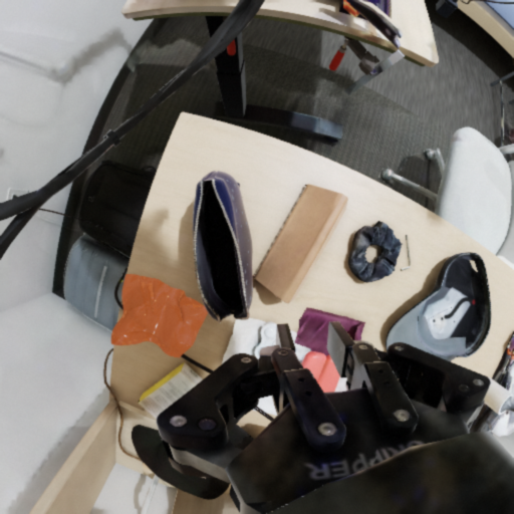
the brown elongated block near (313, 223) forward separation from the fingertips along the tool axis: 17.5 centimeters.
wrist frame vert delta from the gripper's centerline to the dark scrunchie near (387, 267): 1.0 centimeters up.
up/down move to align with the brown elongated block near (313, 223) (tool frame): 7.6 centimeters up.
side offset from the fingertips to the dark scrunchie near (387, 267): 16.9 centimeters right.
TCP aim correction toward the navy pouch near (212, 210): 10.0 centimeters left / 9.4 centimeters up.
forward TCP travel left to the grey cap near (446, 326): 22.6 centimeters.
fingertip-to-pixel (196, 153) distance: 31.6 centimeters.
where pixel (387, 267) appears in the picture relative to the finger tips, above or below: Above.
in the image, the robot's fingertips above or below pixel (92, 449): Above.
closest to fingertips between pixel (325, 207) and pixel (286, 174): Pixel (325, 207).
